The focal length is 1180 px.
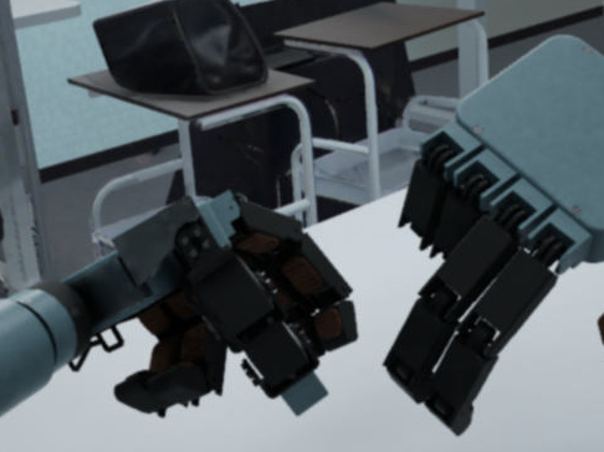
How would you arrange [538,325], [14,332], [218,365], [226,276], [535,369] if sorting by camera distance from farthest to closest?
[538,325]
[535,369]
[218,365]
[226,276]
[14,332]

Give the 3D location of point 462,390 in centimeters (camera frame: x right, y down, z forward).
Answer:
(7.9, 8.1, 57.7)

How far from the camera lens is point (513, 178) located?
58.2cm

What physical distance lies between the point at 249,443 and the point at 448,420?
30.6 centimetres

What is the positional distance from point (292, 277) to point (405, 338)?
11.6 centimetres

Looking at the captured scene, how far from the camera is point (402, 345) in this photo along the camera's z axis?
0.598 meters

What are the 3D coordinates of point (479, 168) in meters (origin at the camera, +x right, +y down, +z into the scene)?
(0.089, -0.029, 0.590)

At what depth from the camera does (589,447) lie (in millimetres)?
835

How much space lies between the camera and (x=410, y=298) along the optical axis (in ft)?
3.569

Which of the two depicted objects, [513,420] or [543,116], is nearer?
[543,116]

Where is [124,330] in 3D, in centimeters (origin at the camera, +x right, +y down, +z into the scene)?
(-15.9, 9.4, 106.9)

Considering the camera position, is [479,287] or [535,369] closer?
[479,287]

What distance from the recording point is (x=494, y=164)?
0.584 metres

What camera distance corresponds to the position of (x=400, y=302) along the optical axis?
108.2 cm

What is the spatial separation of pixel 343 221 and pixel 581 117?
694 mm

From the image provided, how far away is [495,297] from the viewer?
562 mm

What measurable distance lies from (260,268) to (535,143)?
19.3 centimetres

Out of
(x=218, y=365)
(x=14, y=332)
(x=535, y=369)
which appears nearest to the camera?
(x=14, y=332)

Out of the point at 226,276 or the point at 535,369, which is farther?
the point at 535,369

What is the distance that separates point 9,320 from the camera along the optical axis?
1.751ft

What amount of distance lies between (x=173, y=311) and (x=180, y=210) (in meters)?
0.143

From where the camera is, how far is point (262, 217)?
0.666 m

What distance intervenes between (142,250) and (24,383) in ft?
0.262
